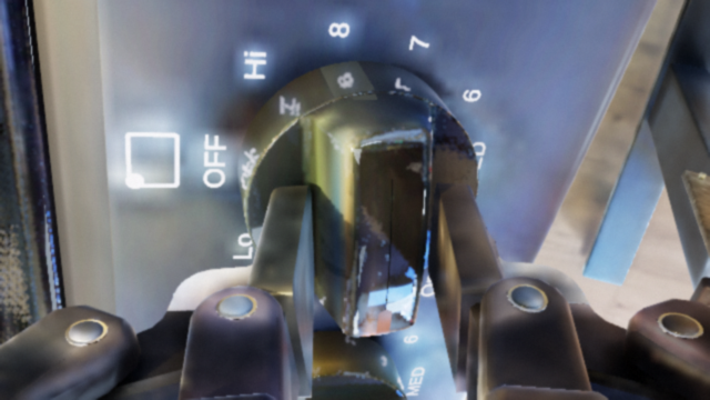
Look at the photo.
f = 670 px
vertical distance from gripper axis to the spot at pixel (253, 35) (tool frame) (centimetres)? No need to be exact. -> 3 up
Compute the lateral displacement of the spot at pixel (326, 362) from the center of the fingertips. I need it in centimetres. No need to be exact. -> 1 left
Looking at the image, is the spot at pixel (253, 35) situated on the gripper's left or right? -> left
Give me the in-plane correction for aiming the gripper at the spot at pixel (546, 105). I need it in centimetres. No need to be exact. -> 4 right, 1 up
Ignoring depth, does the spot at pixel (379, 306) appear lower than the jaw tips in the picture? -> yes
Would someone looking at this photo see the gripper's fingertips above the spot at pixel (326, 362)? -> yes
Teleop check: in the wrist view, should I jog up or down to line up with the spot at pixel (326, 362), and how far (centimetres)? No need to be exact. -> 5 down
